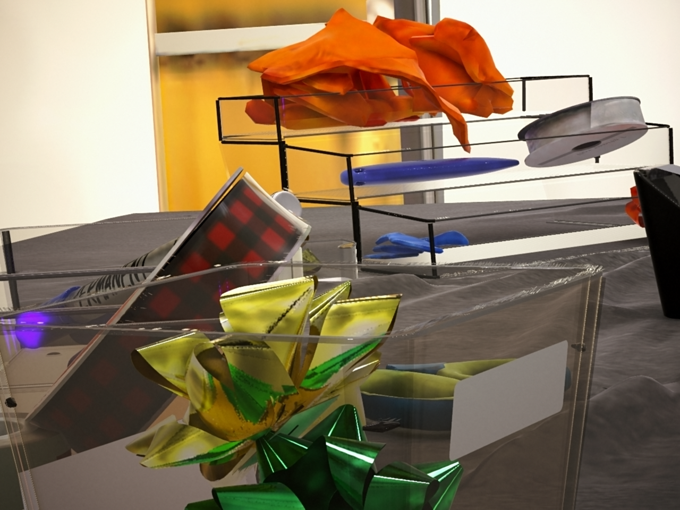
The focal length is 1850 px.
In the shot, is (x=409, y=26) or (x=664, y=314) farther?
(x=409, y=26)

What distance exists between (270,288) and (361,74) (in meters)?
0.82

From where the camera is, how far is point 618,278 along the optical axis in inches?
36.92

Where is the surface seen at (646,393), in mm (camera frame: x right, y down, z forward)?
(103, 46, 617)

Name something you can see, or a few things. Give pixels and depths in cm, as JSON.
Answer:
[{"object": "ribbon spool", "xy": [585, 117], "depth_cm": 115.4}, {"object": "orange cloth", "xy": [423, 65], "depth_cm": 120.1}]

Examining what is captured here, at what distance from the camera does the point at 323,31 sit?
119.0cm

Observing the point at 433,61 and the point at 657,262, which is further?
the point at 433,61

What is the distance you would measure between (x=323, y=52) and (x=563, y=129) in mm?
158

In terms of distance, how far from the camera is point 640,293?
91.2 centimetres

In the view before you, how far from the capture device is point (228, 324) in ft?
1.33

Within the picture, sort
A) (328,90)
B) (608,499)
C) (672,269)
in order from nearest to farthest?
1. (608,499)
2. (672,269)
3. (328,90)

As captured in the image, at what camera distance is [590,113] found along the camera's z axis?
3.788ft

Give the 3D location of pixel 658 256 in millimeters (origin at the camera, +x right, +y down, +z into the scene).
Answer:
(142, 1, 820)

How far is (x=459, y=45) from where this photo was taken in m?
1.19

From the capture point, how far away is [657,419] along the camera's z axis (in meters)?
0.60

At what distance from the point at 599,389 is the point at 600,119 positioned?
1.663 ft

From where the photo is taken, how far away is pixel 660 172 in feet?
2.74

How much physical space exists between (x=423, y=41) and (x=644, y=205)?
16.01 inches
